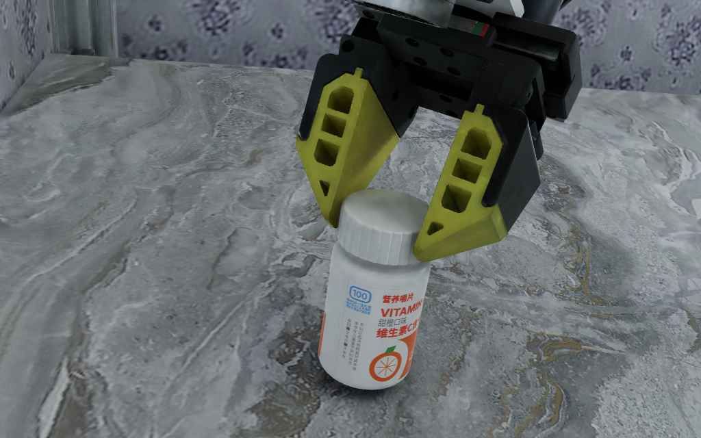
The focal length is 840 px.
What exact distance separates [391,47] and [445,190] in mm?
70

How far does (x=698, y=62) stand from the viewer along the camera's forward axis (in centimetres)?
85.0

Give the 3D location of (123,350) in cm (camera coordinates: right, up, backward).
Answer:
(-10.7, -6.2, -39.6)

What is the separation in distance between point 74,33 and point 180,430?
1.691ft

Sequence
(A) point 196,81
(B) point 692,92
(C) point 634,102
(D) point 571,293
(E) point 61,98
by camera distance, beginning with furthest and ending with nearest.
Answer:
(B) point 692,92 > (C) point 634,102 > (A) point 196,81 > (E) point 61,98 > (D) point 571,293

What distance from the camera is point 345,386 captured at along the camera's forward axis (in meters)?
0.39

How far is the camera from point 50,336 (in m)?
0.40

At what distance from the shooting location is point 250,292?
0.45 metres

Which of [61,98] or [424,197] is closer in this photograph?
[424,197]

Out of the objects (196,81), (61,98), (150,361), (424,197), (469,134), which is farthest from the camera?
(196,81)

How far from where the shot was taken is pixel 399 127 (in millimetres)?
393

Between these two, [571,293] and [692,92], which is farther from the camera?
[692,92]

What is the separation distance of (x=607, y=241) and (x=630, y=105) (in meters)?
0.26

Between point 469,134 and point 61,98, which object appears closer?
point 469,134

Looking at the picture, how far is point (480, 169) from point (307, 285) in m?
0.16

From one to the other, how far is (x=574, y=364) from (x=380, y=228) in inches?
5.61

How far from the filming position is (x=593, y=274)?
1.620 feet

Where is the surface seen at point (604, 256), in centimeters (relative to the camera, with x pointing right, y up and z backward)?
(15.4, -2.3, -51.2)

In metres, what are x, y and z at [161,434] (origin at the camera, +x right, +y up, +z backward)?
(-0.079, -0.090, -0.351)

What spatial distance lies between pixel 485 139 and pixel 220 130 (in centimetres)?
32.8

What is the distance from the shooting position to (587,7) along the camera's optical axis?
0.82 m

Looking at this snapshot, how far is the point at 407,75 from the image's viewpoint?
0.38 meters

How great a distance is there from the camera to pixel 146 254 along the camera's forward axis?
0.47 metres
